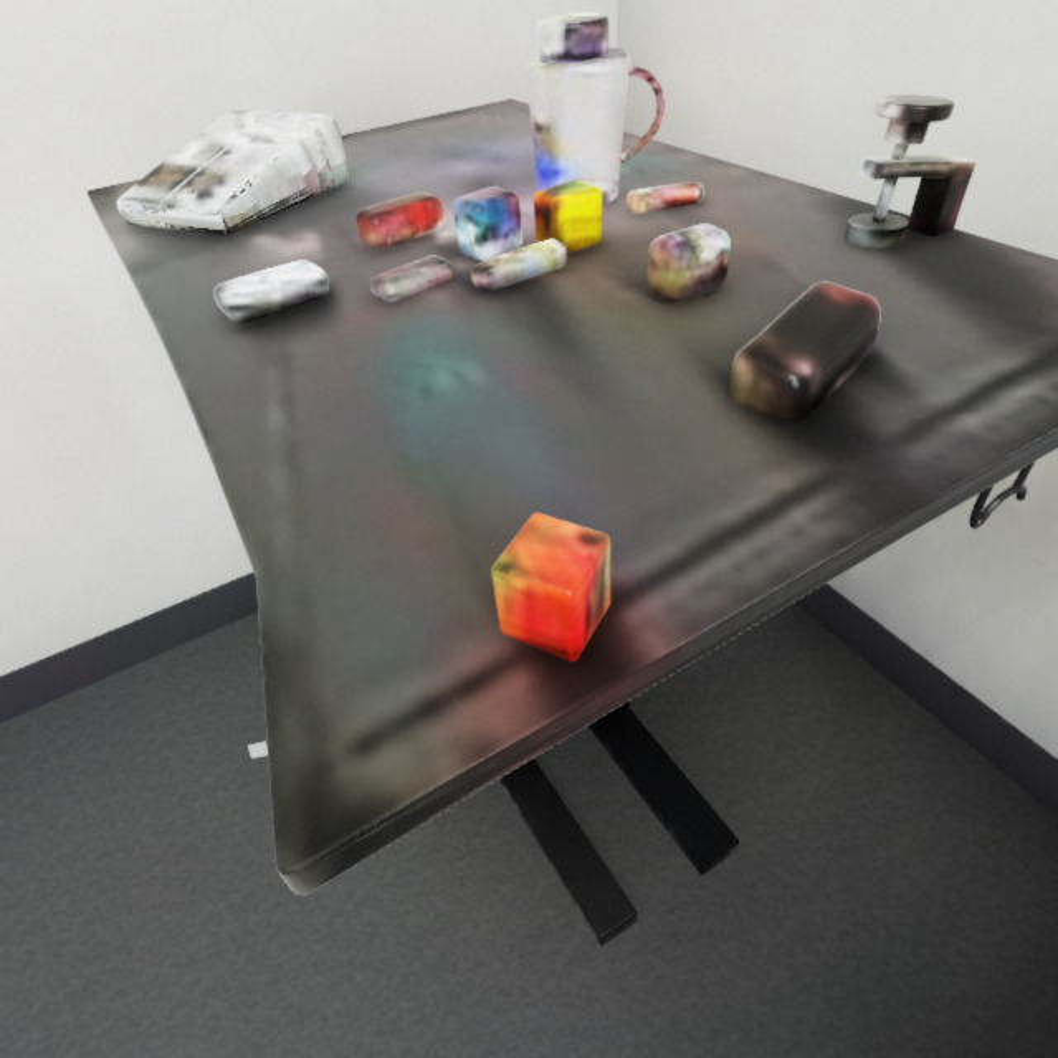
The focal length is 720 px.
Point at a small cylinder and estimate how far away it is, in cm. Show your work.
Position in the image: (686, 195)
Endpoints: (626, 203), (704, 190)
Size in the image = √((704 - 626)² + (203 - 190)²) = 79 px
Physical size ≈ 8.0 cm
Depth = focal length × physical size / size in the image = 720 × 8.0 / 79 = 72.9 cm
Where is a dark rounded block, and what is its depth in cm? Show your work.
Position in the image: (809, 356)
Endpoints: (773, 319), (839, 385)
Size in the image = √((839 - 773)² + (385 - 319)²) = 93 px
Physical size ≈ 5.8 cm
Depth = focal length × physical size / size in the image = 720 × 5.8 / 93 = 44.9 cm
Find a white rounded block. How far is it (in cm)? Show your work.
Position in the image: (286, 278)
Endpoints: (220, 307), (325, 272)
Size in the image = √((325 - 220)² + (307 - 272)²) = 111 px
Physical size ≈ 9.0 cm
Depth = focal length × physical size / size in the image = 720 × 9.0 / 111 = 58.4 cm
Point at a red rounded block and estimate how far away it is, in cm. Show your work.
Position in the image: (422, 212)
Endpoints: (358, 233), (442, 205)
Size in the image = √((442 - 358)² + (233 - 205)²) = 89 px
Physical size ≈ 8.7 cm
Depth = focal length × physical size / size in the image = 720 × 8.7 / 89 = 70.4 cm
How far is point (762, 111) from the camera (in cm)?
98.6
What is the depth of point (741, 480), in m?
0.391
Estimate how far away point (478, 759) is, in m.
0.277
